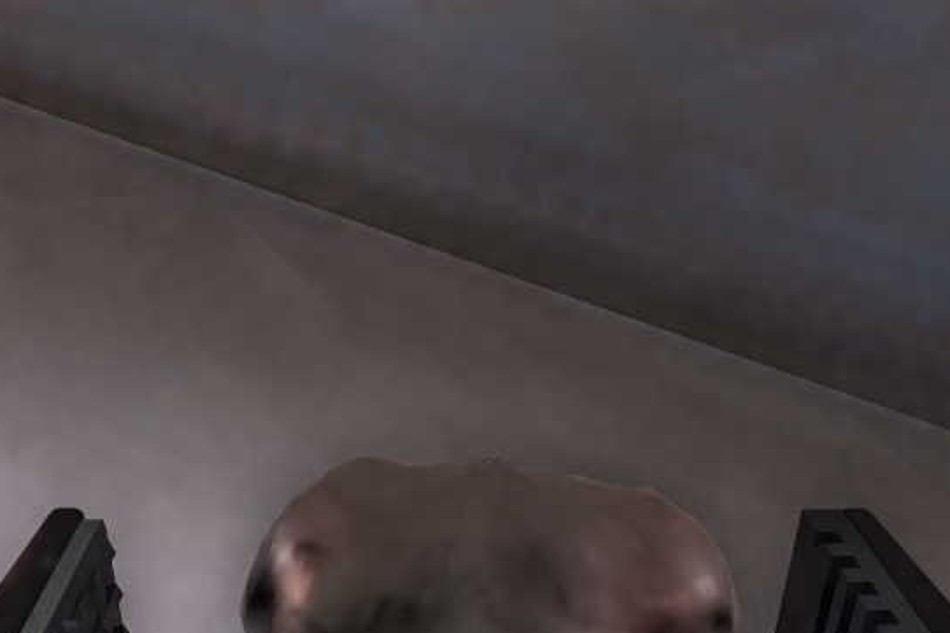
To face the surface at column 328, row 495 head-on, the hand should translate 0.014 metres to the left and 0.010 metres up.
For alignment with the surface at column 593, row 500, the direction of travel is right.
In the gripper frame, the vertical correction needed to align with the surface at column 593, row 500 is 0.010 metres up.
